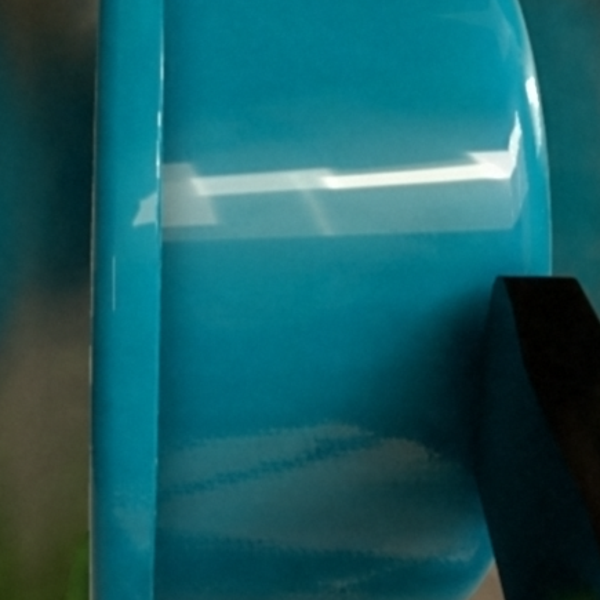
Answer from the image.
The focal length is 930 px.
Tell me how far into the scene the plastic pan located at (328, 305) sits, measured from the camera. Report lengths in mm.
Somewhere near 81 millimeters.
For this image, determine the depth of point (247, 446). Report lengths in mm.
Maybe 83 millimeters.
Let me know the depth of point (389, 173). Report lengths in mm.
Point (389, 173) sits about 82 millimeters away.
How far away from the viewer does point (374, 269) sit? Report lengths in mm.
I'd say 82 millimeters.
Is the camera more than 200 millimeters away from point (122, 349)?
no
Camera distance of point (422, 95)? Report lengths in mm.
84 millimeters or so.
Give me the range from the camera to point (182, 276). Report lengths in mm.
Depth: 77 millimeters.
